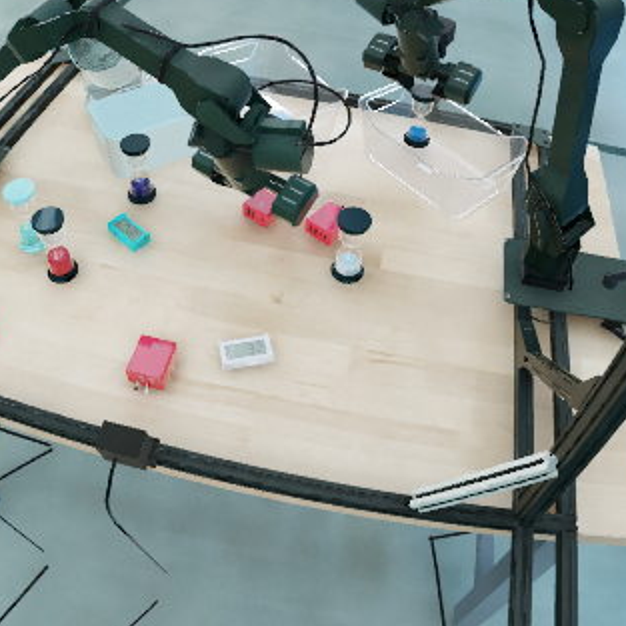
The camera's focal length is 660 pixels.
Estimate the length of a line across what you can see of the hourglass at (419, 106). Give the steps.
Actual span ≈ 11.1 cm
Edge pixels: (416, 147), (422, 84)
Apparent span = √((422 - 416)² + (147 - 84)²) = 63 px
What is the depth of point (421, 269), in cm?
93.2
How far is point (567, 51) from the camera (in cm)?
71.2
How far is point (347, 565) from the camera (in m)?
1.31
